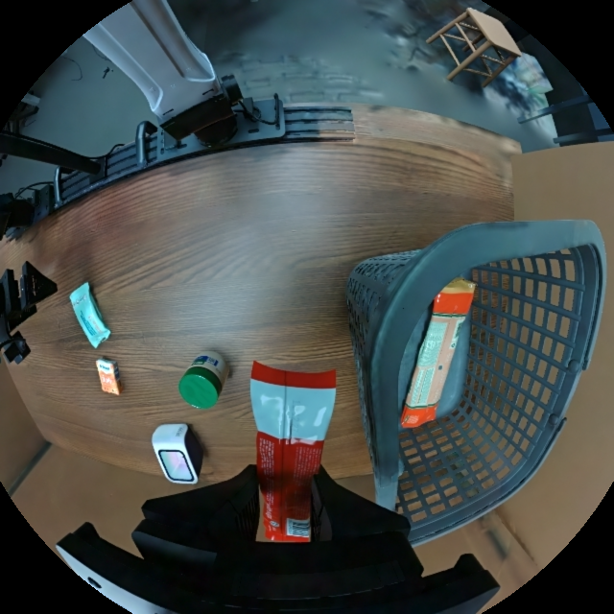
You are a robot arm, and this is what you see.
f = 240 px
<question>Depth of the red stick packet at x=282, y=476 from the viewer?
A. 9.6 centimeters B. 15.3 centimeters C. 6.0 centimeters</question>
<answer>A</answer>
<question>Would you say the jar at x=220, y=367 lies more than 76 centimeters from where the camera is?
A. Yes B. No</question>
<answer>B</answer>
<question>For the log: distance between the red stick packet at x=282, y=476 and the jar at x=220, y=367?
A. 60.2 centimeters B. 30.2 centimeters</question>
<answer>B</answer>
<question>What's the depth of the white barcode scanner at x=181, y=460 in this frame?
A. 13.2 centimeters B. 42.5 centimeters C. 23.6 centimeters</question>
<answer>B</answer>
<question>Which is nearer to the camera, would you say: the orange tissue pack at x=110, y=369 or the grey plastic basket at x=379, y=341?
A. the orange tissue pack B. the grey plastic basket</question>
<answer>B</answer>
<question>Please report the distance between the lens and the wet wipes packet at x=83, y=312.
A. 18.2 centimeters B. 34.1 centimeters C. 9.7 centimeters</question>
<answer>B</answer>
